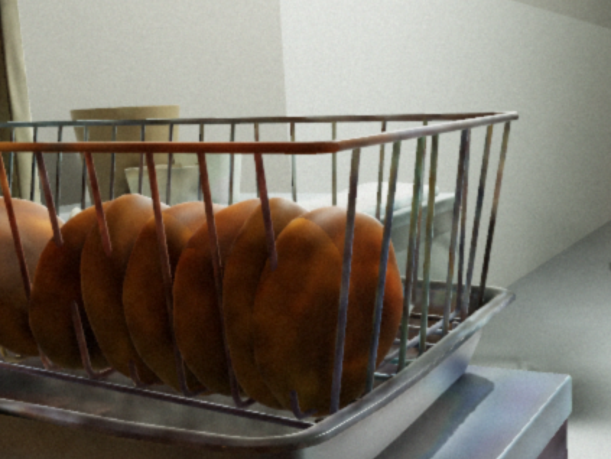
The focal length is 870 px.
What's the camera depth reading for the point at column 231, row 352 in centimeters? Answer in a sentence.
From the viewpoint of this photo, the point at column 231, row 352 is 34.3 cm away.
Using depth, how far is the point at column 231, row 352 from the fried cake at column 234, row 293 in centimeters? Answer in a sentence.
The vector from the point at column 231, row 352 to the fried cake at column 234, row 293 has a length of 2.5 cm.
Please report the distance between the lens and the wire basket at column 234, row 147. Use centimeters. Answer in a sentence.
The distance from the camera to the wire basket at column 234, row 147 is 32.5 cm.
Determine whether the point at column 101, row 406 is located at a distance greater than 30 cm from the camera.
Yes.
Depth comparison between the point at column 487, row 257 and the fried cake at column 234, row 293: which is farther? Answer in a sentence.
As for the point at column 487, row 257 and the fried cake at column 234, row 293, the farther away is the point at column 487, row 257.
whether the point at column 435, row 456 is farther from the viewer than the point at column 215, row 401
No.
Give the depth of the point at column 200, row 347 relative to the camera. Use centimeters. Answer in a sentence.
Judging by eye, the point at column 200, row 347 is 35.3 cm from the camera.
